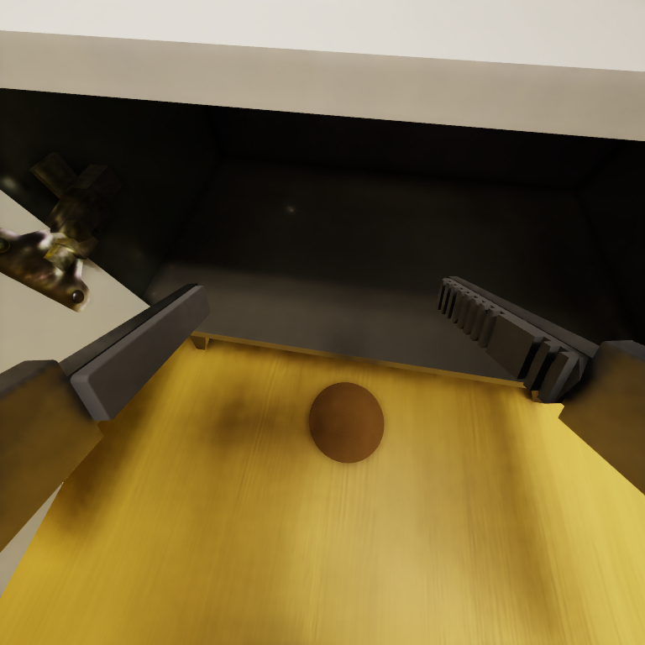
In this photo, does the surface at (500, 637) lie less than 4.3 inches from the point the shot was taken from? no
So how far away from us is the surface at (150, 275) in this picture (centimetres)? roughly 26.2 centimetres
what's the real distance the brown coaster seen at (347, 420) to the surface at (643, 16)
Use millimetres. roughly 329 millimetres
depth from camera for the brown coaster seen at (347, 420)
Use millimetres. roughly 310 millimetres
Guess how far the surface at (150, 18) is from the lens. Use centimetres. roughly 7.5 centimetres
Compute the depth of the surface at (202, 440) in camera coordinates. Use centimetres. roughly 30.7 centimetres
